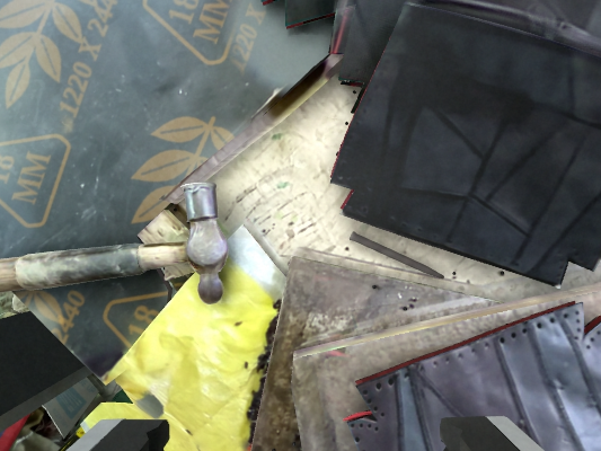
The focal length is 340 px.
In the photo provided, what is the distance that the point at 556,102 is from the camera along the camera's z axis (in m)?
0.220

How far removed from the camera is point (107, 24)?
292mm

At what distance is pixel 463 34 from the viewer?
8.60 inches

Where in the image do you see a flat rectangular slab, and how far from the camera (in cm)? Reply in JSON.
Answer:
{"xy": [333, 291], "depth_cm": 28.1}

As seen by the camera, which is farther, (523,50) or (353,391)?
(353,391)

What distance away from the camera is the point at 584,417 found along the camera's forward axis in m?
0.227

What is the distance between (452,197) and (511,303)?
105 millimetres

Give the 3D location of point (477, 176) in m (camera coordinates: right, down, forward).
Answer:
(0.132, -0.036, 0.245)

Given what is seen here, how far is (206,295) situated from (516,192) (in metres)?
0.246

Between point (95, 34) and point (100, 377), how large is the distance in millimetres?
289

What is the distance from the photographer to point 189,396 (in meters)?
0.288

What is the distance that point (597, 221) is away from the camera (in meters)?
0.240

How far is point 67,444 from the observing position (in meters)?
0.517

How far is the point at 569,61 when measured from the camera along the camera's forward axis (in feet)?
0.697

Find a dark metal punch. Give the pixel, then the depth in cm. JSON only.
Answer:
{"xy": [433, 273], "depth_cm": 29.1}

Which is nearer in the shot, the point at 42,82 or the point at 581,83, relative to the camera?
the point at 581,83

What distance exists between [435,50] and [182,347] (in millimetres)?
297

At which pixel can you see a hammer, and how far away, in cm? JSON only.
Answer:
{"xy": [31, 268], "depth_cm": 26.5}

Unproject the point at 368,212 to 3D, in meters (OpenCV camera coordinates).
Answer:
(0.056, -0.011, 0.274)

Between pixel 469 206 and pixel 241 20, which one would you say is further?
pixel 241 20
